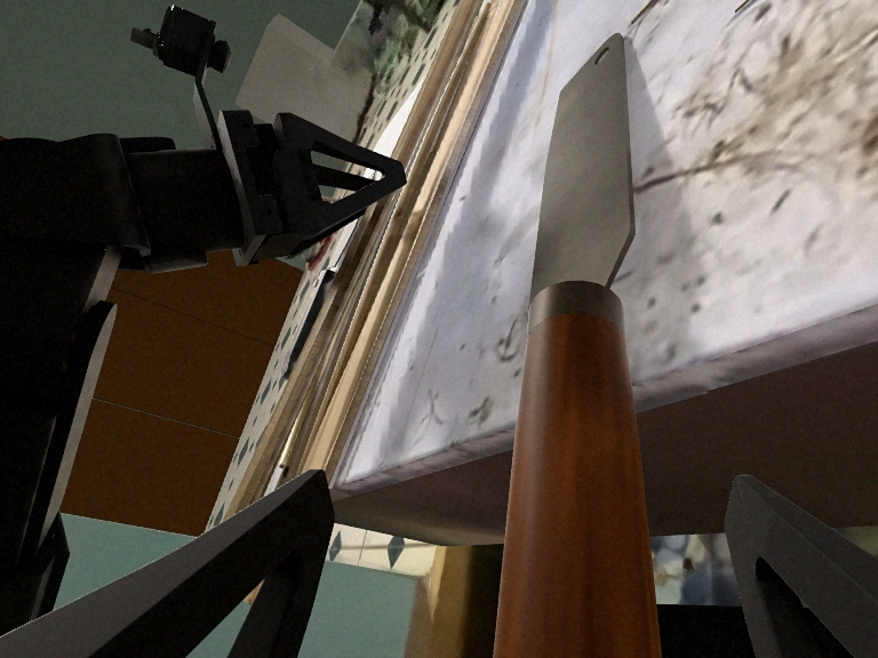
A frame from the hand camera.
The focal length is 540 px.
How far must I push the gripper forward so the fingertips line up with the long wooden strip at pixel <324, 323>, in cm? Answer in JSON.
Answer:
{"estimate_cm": 20.3}
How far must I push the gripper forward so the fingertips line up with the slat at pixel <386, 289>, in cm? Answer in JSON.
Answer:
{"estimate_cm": 28.6}
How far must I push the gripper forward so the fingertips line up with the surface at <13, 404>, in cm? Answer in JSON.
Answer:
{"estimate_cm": 12.1}
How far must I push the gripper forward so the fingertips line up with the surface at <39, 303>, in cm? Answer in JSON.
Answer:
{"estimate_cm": 13.3}
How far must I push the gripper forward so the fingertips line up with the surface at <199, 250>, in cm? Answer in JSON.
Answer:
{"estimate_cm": 19.7}
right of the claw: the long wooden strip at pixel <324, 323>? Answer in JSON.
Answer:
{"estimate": false}
